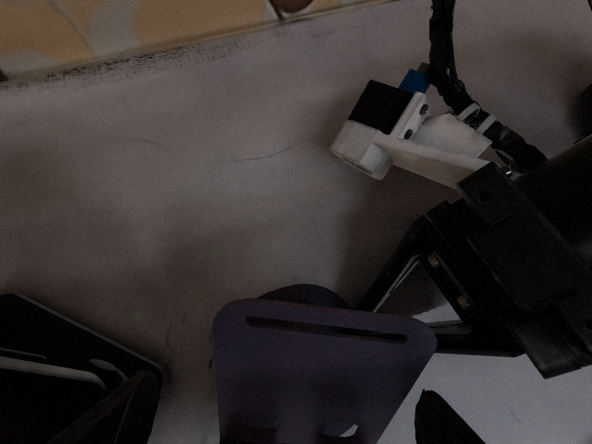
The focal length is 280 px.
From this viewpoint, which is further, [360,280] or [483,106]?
[483,106]

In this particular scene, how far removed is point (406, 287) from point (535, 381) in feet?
0.279

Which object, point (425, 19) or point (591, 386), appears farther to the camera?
point (425, 19)

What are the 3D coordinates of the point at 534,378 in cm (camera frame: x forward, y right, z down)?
(16.2, 13.7, 9.0)

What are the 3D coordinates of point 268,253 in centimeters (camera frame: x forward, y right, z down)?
(18.7, -1.8, 2.1)

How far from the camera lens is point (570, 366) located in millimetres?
83

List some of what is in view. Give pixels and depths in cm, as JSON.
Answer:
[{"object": "purple-grey phone stand", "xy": [304, 395], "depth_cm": 8.8}]

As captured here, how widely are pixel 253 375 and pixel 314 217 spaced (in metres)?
0.127

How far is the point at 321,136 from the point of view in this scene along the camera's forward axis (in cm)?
22.7

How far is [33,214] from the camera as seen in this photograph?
193 millimetres

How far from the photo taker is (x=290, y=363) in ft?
0.260

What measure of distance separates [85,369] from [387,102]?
0.627ft

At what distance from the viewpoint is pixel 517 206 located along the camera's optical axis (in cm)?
9.0

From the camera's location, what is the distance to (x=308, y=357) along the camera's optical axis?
0.077m

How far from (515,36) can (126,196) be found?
1.279ft

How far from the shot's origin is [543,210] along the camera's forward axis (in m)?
0.105

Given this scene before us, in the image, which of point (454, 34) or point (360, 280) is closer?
point (360, 280)

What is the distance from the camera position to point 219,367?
0.270ft
